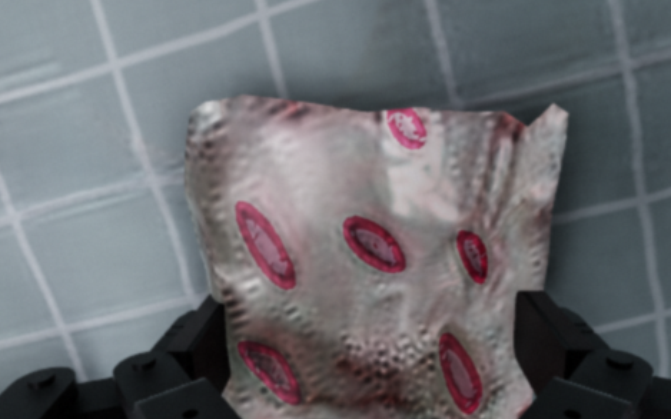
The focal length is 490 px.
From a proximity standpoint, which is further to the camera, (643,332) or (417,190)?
(643,332)

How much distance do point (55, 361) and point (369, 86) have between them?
0.467 feet

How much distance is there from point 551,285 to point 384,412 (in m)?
0.065

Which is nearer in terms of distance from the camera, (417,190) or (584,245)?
(417,190)

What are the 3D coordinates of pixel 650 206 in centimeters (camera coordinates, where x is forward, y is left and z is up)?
(14.6, -9.5, 0.1)

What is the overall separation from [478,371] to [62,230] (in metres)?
0.139

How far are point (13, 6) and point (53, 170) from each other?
0.049m

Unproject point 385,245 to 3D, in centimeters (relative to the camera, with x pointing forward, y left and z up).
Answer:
(13.5, -1.4, -1.0)

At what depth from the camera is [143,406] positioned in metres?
0.083

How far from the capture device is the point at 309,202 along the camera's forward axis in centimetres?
12.8

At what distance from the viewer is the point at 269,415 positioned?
0.467ft

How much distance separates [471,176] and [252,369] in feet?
0.265

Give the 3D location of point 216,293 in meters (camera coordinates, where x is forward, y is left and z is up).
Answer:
(0.139, 0.033, -0.024)

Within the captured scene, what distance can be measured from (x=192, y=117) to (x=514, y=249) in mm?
95

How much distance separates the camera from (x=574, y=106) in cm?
14.0

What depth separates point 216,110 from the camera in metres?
0.124

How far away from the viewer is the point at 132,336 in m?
0.169

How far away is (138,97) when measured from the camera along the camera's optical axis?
5.93 inches

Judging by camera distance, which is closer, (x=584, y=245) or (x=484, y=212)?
(x=484, y=212)

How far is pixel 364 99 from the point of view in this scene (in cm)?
14.5

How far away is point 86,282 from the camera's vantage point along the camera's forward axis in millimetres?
165
